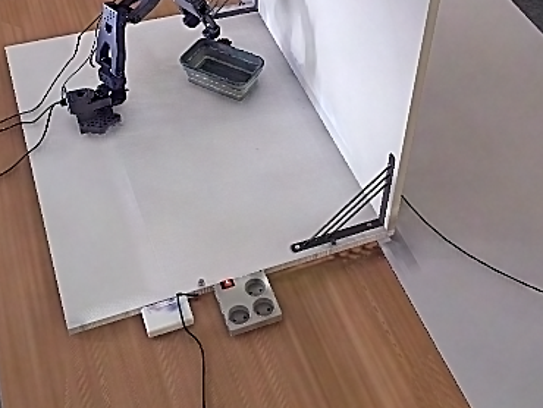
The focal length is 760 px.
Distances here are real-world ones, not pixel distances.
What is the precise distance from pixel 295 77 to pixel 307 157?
0.259 meters

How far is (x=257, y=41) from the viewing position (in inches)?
72.76

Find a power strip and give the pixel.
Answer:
[251, 295]

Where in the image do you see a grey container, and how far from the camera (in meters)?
(213, 63), 1.787 meters

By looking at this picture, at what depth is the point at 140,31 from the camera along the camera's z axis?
6.125 ft

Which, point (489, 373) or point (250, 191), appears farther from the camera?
point (250, 191)

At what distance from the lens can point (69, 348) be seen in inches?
52.61

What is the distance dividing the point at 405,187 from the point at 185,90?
1.786ft

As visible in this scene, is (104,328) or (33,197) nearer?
(104,328)

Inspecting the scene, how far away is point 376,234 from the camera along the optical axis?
146.9cm

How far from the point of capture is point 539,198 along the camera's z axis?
1.552 m

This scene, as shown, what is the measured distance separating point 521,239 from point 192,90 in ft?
2.586

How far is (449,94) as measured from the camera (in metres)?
1.759

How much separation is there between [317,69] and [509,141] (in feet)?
1.510

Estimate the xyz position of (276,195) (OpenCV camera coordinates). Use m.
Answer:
(0.011, -0.016, 1.531)

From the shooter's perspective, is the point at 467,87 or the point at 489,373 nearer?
the point at 489,373

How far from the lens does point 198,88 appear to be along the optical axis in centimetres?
173.5

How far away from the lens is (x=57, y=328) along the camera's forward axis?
4.468ft

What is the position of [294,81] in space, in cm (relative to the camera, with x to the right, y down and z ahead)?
(5.2, -28.3, 175.6)
